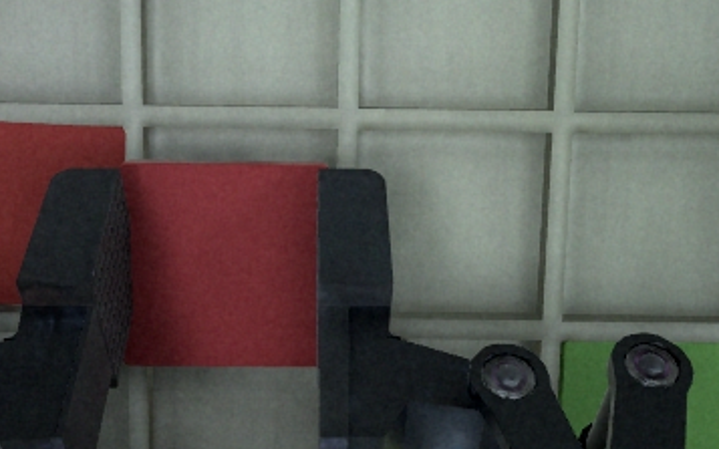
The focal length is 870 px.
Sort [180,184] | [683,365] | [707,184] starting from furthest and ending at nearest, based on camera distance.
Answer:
[707,184] > [180,184] > [683,365]

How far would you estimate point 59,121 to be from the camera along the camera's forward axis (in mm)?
116

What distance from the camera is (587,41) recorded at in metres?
0.121

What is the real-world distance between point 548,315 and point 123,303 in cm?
5.9

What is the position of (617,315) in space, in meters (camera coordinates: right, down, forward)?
(0.037, 0.013, 0.129)

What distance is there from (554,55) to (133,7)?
0.187 ft

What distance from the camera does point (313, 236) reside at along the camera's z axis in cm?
10.7

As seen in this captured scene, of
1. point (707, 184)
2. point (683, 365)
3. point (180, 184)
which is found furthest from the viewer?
point (707, 184)

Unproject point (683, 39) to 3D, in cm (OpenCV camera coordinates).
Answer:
(4.5, -2.6, 12.2)

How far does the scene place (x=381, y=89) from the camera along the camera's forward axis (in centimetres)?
12.1

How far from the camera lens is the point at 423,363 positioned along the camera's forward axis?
86 millimetres

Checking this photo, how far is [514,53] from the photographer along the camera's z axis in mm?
121

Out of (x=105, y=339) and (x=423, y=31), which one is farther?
(x=423, y=31)

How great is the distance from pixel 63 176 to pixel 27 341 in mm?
21

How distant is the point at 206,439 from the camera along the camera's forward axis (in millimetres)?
130

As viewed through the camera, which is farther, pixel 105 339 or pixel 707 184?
pixel 707 184

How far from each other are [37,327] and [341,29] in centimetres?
5.5

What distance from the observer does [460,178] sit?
0.407 feet

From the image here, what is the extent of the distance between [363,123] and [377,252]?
0.102 ft

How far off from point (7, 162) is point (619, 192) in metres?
0.085

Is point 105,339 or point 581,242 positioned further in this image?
point 581,242

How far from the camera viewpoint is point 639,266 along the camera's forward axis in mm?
128

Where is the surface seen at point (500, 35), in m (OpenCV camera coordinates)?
(0.019, -0.026, 0.121)
